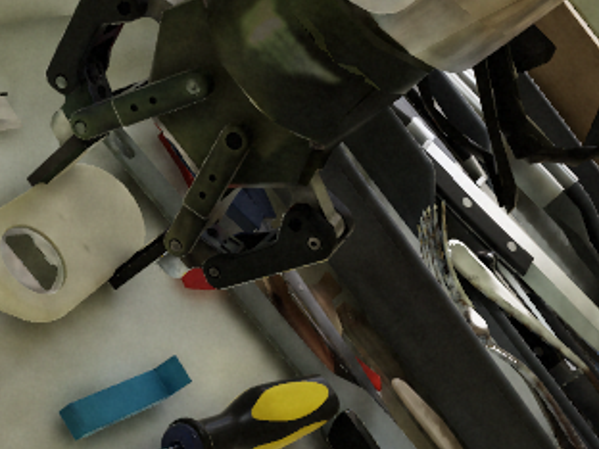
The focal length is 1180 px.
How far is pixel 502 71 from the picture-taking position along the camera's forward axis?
450 millimetres

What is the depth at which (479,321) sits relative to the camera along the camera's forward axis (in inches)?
26.96

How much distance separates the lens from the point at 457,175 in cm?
76.1

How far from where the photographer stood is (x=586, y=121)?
898 mm

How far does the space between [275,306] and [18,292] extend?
0.166 m

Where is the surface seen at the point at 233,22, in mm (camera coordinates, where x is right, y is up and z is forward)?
(-23, 68, 402)

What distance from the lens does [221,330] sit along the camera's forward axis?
0.542 meters

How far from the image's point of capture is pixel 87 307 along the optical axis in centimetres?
48.7

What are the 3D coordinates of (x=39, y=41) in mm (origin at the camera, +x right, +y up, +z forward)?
(-127, 89, 571)

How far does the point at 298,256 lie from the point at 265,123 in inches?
2.06

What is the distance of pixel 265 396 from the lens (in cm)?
49.1

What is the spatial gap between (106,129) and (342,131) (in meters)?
0.099

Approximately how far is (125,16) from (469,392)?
11.19 inches

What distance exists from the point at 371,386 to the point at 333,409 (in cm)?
7.4

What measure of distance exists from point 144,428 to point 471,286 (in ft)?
0.958

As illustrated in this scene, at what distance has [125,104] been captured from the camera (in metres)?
0.448

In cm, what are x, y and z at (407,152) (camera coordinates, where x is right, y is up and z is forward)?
(6.3, 4.2, 70.3)

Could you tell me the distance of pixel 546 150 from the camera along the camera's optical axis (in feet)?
1.524
